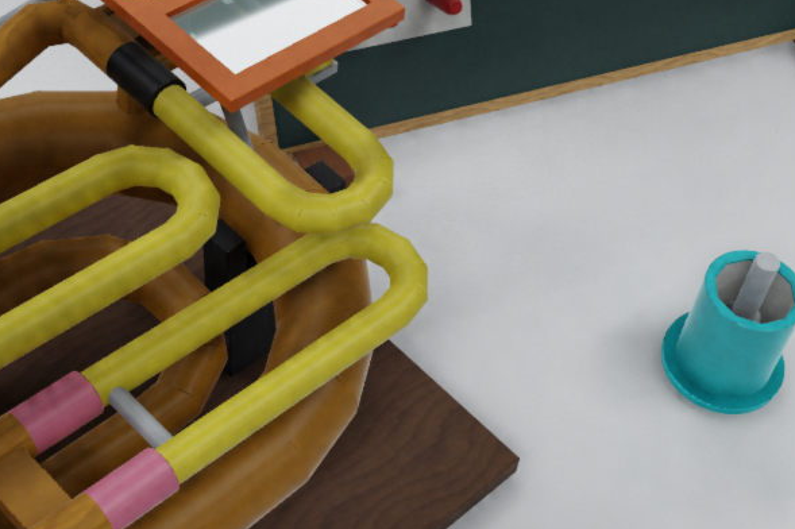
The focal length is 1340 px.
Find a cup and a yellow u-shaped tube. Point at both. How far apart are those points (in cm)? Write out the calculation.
Cup: pixel (737, 367), depth ≈ 54.6 cm
Yellow u-shaped tube: pixel (362, 158), depth ≈ 41.2 cm
Gap in the image plane ≈ 15.4 cm
Depth gap = 54.6 - 41.2 = 13.4 cm
Straight-line distance = sqrt(gap in the image plane^2 + depth gap^2) = sqrt(15.4^2 + 13.4^2) = 20.4 cm
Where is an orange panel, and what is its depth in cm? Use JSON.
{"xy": [239, 43], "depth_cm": 39.3}
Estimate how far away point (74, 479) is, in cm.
39.9
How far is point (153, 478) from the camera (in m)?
0.362
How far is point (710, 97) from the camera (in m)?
0.682
